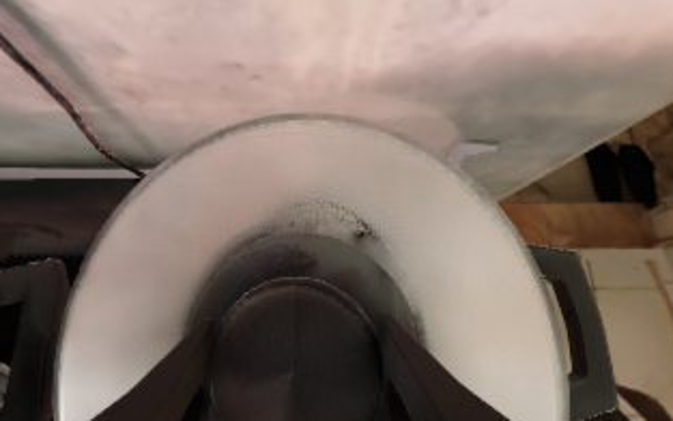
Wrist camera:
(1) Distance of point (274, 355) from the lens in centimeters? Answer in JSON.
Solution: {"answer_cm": 10.3}
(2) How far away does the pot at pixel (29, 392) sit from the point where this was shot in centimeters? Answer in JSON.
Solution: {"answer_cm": 17.0}
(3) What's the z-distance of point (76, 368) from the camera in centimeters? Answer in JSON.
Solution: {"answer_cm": 13.0}
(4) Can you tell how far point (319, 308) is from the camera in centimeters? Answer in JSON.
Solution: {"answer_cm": 10.6}
